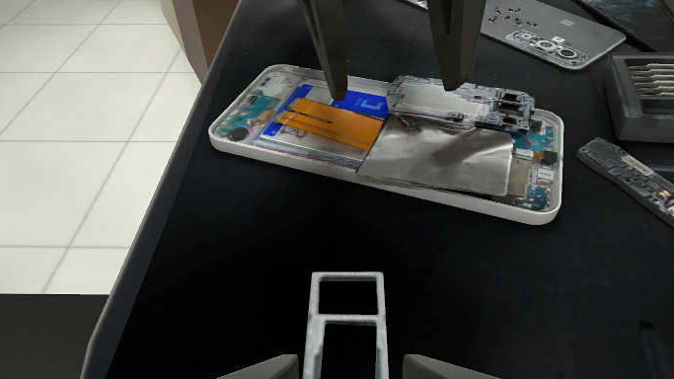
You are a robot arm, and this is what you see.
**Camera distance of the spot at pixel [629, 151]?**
218 millimeters

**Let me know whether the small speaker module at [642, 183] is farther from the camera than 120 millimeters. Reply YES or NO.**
YES

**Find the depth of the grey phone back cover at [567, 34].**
301 millimeters

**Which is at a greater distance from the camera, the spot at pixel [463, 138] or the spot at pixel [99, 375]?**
the spot at pixel [463, 138]

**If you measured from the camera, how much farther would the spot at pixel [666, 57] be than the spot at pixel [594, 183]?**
37 millimeters

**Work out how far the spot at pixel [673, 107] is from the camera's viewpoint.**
214 millimeters

